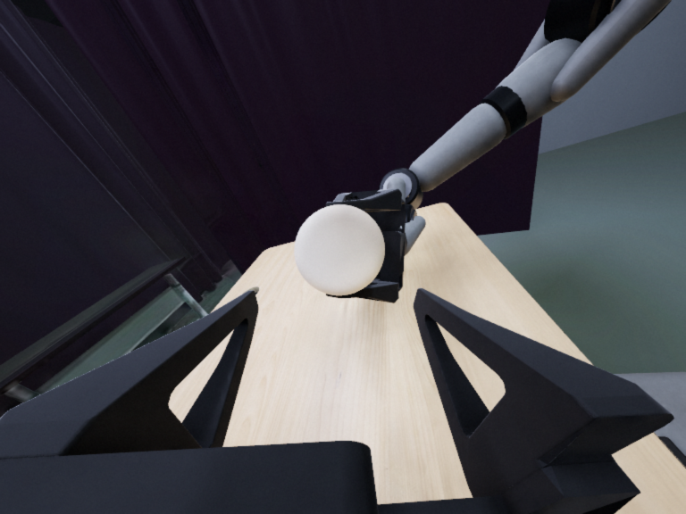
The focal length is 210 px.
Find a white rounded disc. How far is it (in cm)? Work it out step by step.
Position in the image: (356, 249)
Endpoints: (307, 282), (371, 217)
Apparent size = √((371 − 307)² + (282 − 217)²) = 91 px
Actual size ≈ 6.3 cm
Depth = focal length × actual size / apparent size = 210 × 6.3 / 91 = 14.5 cm
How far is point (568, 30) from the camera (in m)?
0.232
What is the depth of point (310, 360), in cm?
29.3
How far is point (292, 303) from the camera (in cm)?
41.7
